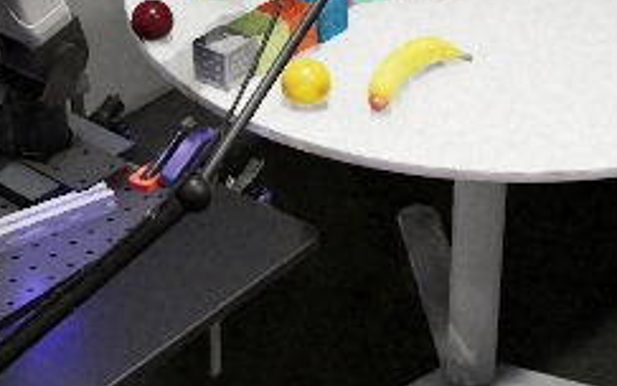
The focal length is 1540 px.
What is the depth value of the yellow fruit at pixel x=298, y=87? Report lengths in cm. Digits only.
177

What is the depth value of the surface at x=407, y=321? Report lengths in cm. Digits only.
262

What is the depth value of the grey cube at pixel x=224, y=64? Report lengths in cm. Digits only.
181

